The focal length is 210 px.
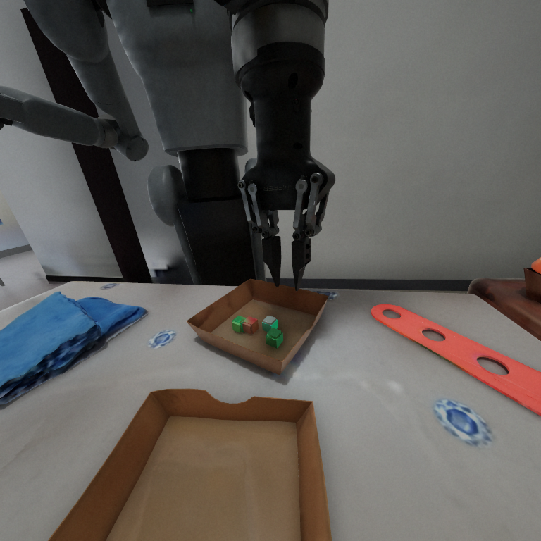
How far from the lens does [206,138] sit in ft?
1.31

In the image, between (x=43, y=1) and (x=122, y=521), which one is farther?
(x=43, y=1)

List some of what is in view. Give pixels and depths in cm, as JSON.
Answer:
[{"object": "blue cloth", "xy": [82, 332], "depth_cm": 24.4}, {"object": "brown cardboard tray", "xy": [259, 304], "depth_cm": 33.6}]

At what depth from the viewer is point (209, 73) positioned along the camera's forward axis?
0.36 metres

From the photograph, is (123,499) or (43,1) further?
(43,1)

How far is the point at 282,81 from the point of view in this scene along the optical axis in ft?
0.50

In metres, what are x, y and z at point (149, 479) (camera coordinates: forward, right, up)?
(0.142, -0.083, -0.143)

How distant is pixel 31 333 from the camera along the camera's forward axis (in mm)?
255

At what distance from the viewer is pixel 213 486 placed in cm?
13.6

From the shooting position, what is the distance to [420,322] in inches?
10.40

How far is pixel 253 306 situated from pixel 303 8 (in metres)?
0.31

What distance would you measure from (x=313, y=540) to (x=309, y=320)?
199mm

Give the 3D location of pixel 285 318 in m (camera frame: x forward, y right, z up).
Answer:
(0.299, 0.022, -0.069)

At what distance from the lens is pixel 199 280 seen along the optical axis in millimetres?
586

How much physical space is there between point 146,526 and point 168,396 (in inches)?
2.70

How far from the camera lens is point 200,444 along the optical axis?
15.9cm

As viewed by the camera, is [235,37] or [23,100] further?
[23,100]

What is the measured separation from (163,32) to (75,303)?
0.44 meters
